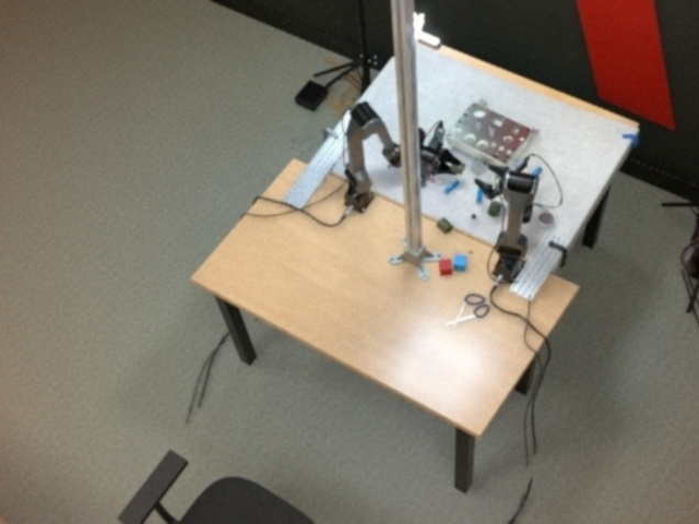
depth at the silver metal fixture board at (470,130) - 3.48 metres
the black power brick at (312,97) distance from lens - 4.62 metres
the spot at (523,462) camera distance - 3.66 metres
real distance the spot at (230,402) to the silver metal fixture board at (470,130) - 1.43 metres
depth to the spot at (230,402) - 3.89 metres
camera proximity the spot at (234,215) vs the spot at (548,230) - the spot at (548,230)
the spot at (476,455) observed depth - 3.69 metres
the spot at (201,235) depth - 4.32 metres
